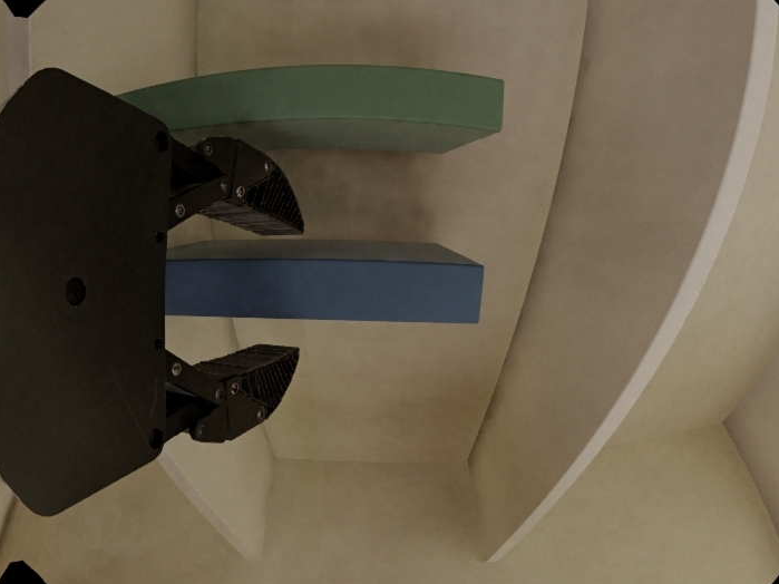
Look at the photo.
Question: In a straight line, how far is the spot at (672, 205) from the fingertips? (in m) Digits only.
Answer: 0.239

Question: In a straight line, how far is the spot at (328, 347) from the fingertips? (in m) Digits only.
Answer: 0.260

Question: In a straight line, how far is the spot at (573, 143) from the fingertips? (in m) Digits only.
Answer: 0.286

